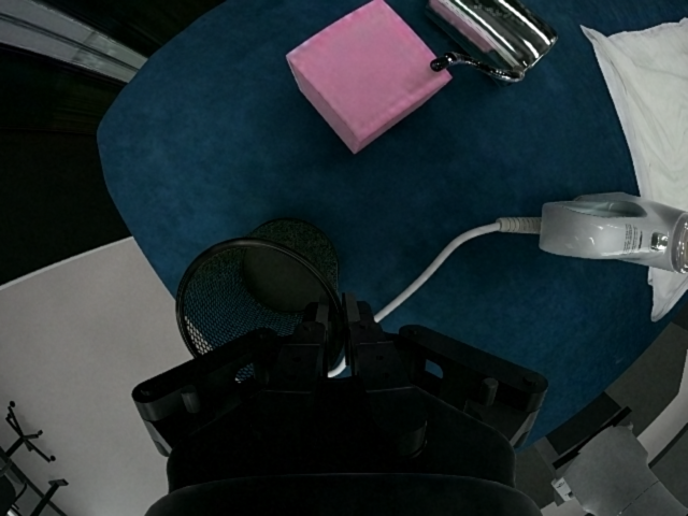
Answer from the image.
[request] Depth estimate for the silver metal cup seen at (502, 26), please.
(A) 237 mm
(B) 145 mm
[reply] B
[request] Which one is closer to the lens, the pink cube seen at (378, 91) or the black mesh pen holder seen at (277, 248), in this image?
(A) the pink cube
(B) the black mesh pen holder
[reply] B
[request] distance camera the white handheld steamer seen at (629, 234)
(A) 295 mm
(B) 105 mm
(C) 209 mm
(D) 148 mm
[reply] D
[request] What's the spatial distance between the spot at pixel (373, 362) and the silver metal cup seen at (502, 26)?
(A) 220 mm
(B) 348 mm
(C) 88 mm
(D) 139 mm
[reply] A
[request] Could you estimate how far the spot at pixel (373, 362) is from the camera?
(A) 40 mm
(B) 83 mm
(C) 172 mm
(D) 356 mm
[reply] B
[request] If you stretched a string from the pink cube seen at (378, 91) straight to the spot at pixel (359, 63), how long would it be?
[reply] 20 mm
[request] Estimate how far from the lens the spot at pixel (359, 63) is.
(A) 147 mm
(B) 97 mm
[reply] A
